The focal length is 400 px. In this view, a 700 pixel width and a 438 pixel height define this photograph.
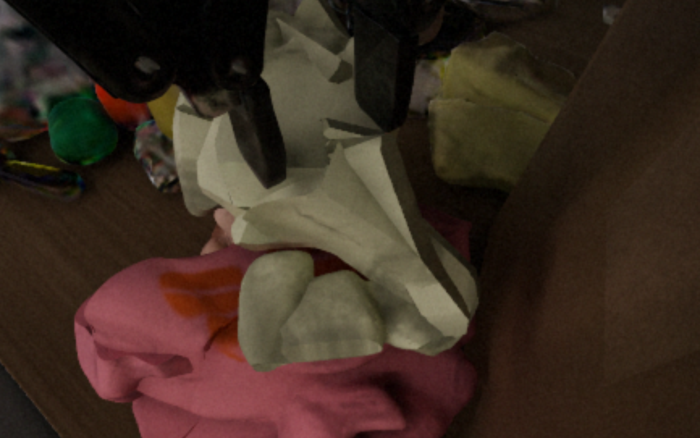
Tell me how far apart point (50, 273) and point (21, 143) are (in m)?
0.170

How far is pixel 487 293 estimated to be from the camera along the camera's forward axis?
0.285m

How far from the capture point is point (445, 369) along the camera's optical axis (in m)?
0.211

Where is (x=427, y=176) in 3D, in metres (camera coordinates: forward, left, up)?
(0.397, -0.076, 0.041)

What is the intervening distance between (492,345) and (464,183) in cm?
17.6

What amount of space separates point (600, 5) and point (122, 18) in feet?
2.394

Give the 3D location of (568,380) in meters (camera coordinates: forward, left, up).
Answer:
(0.128, -0.069, -0.051)

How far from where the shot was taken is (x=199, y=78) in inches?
3.41

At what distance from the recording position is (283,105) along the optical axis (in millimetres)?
147

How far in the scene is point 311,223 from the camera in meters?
0.133

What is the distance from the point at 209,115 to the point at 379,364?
0.485 ft

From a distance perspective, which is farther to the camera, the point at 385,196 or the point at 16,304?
the point at 16,304

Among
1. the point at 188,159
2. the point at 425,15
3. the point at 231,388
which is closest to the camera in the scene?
the point at 425,15

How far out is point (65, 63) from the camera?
15.73 inches

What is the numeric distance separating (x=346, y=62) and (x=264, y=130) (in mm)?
73

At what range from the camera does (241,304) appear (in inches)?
5.76

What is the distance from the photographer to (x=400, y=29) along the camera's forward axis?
0.112 m

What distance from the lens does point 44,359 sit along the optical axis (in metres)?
0.280

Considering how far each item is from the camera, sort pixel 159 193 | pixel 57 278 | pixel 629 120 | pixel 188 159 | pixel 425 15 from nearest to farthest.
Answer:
pixel 425 15 → pixel 629 120 → pixel 188 159 → pixel 57 278 → pixel 159 193

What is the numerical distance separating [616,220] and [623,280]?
2.5cm

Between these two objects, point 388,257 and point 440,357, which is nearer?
point 388,257

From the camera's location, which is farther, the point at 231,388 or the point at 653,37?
the point at 231,388

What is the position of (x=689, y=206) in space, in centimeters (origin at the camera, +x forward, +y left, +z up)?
(9.8, -8.1, 0.3)
